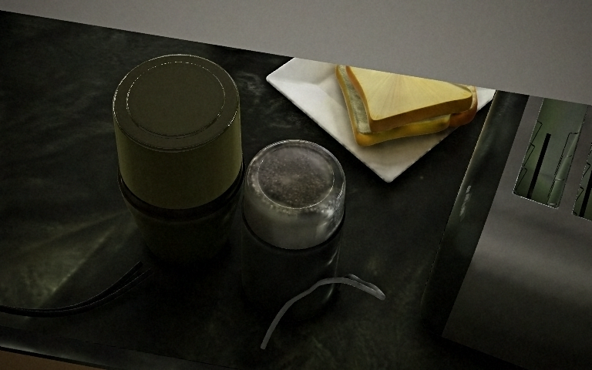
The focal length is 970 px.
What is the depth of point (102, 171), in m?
0.977
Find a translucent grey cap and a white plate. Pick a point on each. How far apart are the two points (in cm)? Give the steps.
Translucent grey cap: pixel (309, 207), depth ≈ 75.8 cm
White plate: pixel (389, 160), depth ≈ 98.2 cm
Difference in the image plane ≈ 9.5 cm
Depth difference = 98.2 − 75.8 = 22.4 cm
Straight-line distance = √(difference in the image plane² + depth difference²) = √(9.5² + 22.4²) = 24.3 cm
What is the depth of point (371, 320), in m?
0.898
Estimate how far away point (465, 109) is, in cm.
98.7
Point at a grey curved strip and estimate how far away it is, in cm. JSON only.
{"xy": [373, 291], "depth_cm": 80.9}
